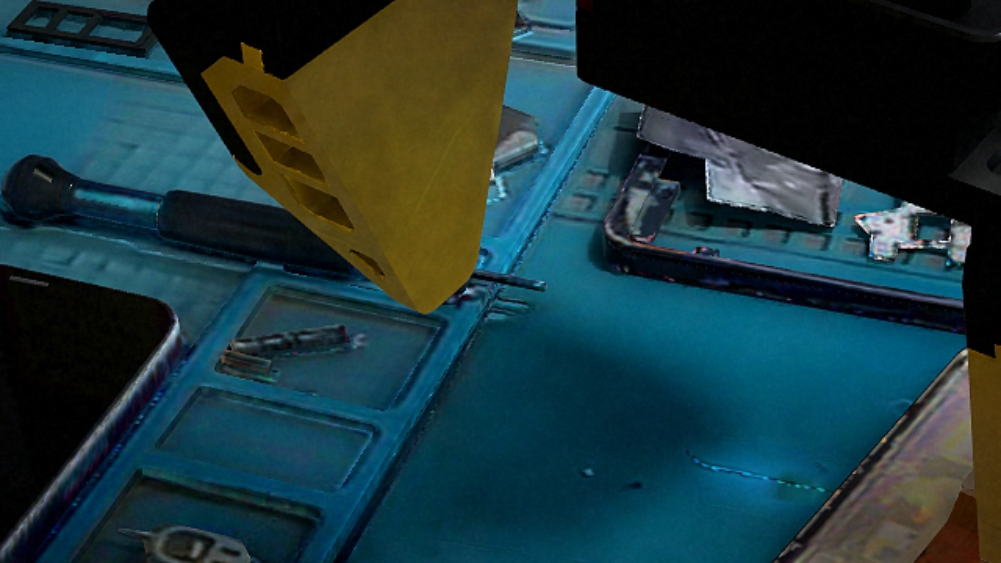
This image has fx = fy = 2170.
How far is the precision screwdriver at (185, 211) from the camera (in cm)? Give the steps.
Real size ≈ 1.1 cm
Endpoints: (179, 242), (189, 191)
Size in pixels = √((189 − 179)² + (242 − 191)²) = 52 px
Distance from the camera = focal length × real size ÷ size in pixels = 2170 × 1.1 ÷ 52 = 45.9 cm
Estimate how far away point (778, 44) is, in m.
0.234
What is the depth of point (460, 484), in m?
0.391
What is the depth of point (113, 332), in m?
0.416
